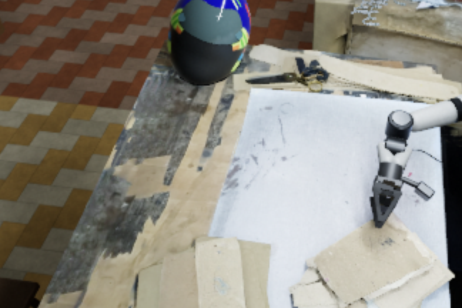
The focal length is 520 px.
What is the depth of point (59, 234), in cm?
230.6
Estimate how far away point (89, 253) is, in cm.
121.0
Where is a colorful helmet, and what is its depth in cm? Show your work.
Pixel: (210, 13)
Opposite edges: (168, 30), (249, 30)
Apparent size = 249 - 168 = 81 px
Actual size ≈ 24.5 cm
Distance = focal length * actual size / apparent size = 520 * 24.5 / 81 = 157.3 cm
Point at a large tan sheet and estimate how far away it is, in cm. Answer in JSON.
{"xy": [257, 297], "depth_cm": 113.4}
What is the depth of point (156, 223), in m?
1.27
